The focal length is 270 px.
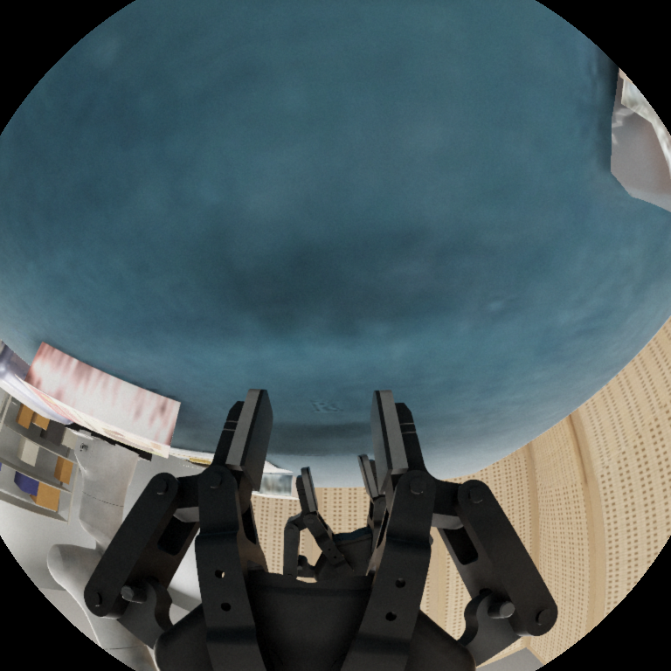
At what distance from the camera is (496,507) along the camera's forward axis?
0.194 feet

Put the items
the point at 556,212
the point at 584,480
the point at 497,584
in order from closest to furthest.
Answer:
the point at 497,584 → the point at 556,212 → the point at 584,480

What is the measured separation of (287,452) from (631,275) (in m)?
0.38

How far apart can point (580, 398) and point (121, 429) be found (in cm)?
46.8

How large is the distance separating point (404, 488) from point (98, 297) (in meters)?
0.16

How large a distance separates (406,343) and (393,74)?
113 mm

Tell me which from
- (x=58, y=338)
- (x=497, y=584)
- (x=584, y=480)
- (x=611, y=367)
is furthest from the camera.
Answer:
(x=584, y=480)

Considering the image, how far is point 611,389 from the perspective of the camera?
46.4 cm

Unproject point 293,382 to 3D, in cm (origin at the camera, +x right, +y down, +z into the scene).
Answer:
(-2.6, 2.9, 16.5)

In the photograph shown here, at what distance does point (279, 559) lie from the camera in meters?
0.82

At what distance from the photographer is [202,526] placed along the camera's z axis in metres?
0.06

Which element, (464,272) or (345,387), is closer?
(464,272)

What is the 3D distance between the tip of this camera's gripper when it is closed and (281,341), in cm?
4.2

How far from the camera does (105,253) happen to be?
0.269 ft

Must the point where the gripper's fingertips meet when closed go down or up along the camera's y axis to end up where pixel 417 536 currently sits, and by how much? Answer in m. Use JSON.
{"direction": "down", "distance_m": 0.022}

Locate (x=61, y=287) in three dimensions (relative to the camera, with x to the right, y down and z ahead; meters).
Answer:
(-0.154, -0.027, 0.093)

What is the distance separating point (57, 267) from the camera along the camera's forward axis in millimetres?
83

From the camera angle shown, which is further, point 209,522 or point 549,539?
point 549,539

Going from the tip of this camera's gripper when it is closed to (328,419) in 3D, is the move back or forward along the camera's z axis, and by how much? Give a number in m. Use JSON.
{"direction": "forward", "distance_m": 0.111}

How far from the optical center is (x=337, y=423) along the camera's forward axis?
22.6 cm

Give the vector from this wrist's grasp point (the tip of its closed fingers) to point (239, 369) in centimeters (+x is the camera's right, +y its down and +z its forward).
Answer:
(-5.1, -1.2, 4.6)

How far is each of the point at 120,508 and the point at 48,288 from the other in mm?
593

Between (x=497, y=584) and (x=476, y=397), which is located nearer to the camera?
(x=497, y=584)

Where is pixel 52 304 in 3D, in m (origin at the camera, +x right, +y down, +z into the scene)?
(-0.181, -0.020, 0.103)

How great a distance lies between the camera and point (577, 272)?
0.09 m

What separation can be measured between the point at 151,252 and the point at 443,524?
145 mm

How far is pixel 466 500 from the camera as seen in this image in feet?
0.21
